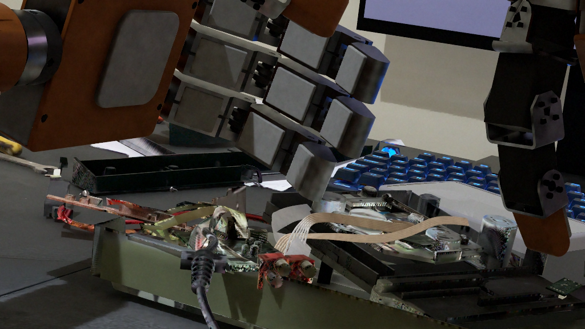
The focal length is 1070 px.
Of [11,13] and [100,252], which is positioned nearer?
[11,13]

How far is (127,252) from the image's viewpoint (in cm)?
63.3

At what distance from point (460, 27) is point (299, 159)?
525 mm

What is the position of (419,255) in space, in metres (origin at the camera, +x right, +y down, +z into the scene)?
(0.078, 0.056, 0.659)

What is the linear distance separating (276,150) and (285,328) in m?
0.17

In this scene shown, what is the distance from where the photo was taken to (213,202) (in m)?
0.76

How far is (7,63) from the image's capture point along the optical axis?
551 mm

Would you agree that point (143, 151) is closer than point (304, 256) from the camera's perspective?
No

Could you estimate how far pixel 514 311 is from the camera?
62.2cm

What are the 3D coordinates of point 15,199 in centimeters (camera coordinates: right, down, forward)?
(-21.8, 2.7, 83.8)

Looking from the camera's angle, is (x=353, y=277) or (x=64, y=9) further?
(x=353, y=277)

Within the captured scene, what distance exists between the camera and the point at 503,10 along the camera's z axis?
1146mm

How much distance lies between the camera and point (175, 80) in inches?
29.08

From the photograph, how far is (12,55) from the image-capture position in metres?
0.55

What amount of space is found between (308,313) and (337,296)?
0.02 meters

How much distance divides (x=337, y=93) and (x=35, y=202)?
0.27 meters

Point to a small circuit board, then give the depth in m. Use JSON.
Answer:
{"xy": [563, 290], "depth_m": 0.673}

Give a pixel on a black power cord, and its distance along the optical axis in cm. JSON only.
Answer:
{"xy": [207, 263], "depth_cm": 56.1}

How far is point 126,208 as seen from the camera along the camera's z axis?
755 mm
